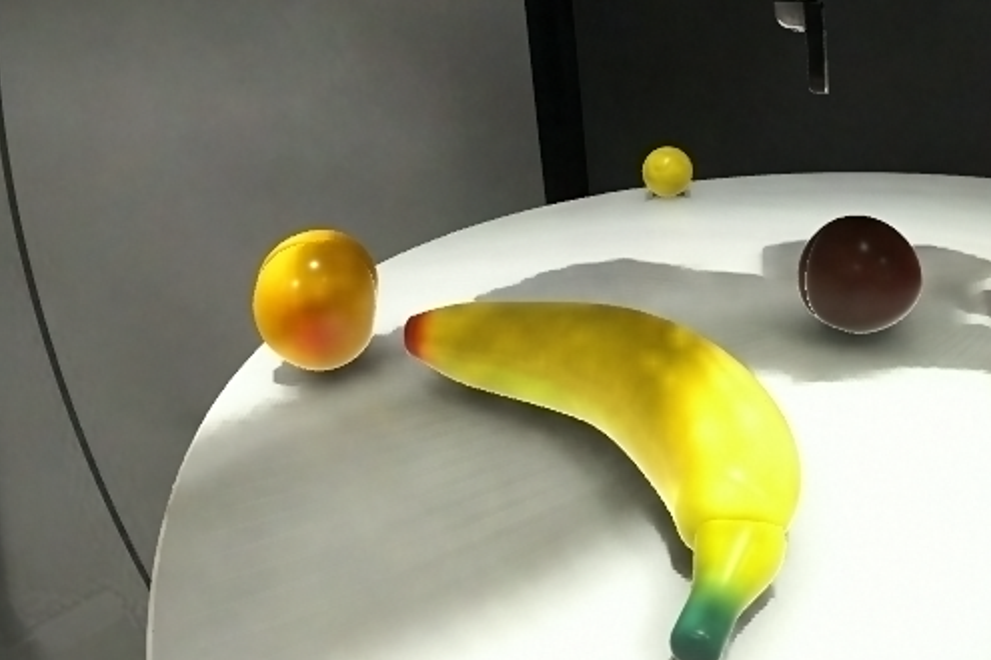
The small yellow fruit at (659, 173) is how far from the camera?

62.8 centimeters

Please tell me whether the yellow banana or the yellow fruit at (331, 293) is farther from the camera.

the yellow fruit

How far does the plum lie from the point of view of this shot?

22.1 centimeters

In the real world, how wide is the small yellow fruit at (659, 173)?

5.1 centimeters

